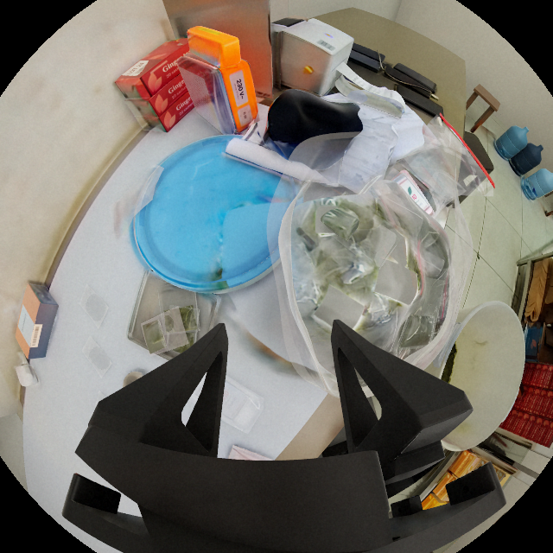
Operator: From the camera, how far is the red carton @ (149, 108), in cm?
Robot: 36.1
Operator: From the camera, how far is the large clear bag @ (422, 166), in cm?
Robot: 22.9
Operator: From the camera, how far is the point at (321, 131), in cm?
Robot: 35.9
Operator: From the camera, how far is the point at (212, 378), in cm?
Robot: 9.6
Operator: From the camera, how far is the orange clear plastic case @ (214, 99), in cm?
Robot: 32.4
